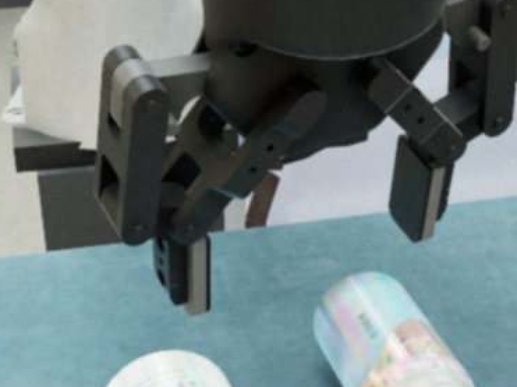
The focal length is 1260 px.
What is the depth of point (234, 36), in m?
0.365
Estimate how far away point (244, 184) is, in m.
0.400
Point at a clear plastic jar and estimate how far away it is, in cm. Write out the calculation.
Location: (356, 320)
Endpoints: (338, 377), (426, 317)
Span in the image = sqrt((426 - 338)^2 + (377 - 317)^2) = 107 px
Actual span ≈ 5.3 cm
Distance = focal length * actual span / span in the image = 1260 * 5.3 / 107 = 62.4 cm
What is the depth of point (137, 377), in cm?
56.4
